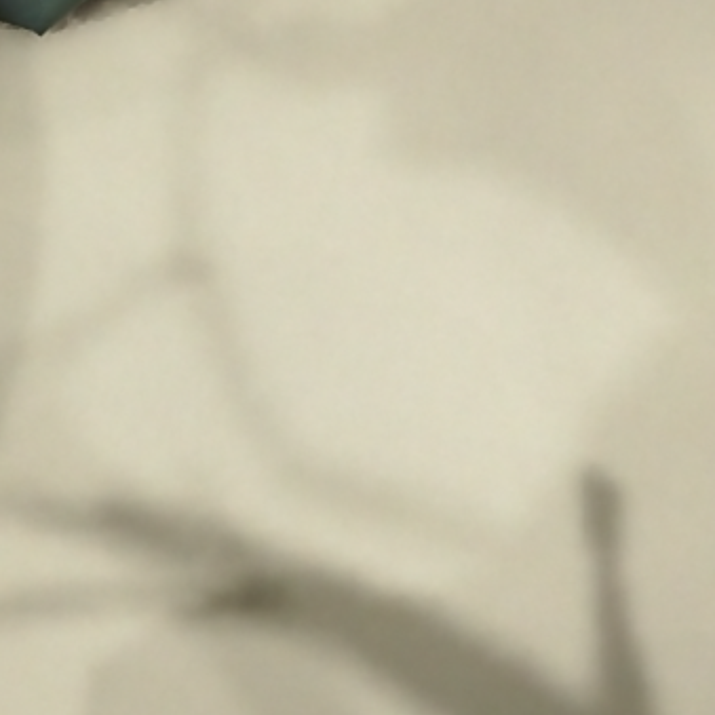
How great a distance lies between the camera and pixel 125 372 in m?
0.095

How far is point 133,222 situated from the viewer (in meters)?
0.103

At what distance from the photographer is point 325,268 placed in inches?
3.72

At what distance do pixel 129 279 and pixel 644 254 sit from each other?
0.303 feet

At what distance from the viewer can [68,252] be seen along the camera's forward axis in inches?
4.07

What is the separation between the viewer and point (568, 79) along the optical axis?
103 millimetres

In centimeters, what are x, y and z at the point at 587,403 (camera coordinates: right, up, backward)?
(4.1, -1.0, -7.8)

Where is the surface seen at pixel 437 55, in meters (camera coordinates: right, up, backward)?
(0.019, 0.054, -0.109)

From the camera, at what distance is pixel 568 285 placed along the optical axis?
3.40 inches

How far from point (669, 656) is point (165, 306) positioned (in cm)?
10.4

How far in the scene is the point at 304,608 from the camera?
2.91 inches

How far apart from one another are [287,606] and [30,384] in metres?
0.060

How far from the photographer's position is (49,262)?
0.103m

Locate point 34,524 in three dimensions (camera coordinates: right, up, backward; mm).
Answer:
(-52, -31, -87)

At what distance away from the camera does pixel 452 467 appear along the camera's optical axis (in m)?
0.078
